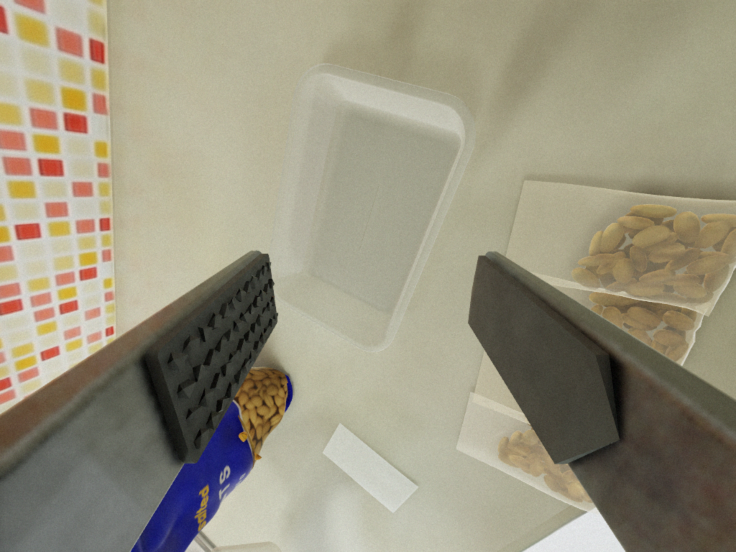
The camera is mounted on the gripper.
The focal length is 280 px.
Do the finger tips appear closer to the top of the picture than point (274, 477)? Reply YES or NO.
YES

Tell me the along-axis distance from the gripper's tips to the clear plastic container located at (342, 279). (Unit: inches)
About 5.6 in

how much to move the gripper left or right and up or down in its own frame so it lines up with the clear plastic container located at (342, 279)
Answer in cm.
Left: 2.4 cm, down: 5.7 cm

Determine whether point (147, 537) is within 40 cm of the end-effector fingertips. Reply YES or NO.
YES

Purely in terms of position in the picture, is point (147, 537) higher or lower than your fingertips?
Lower

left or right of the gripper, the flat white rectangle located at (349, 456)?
Left

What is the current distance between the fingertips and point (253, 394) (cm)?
About 24.9 cm

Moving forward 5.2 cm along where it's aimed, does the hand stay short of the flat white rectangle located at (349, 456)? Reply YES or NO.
YES

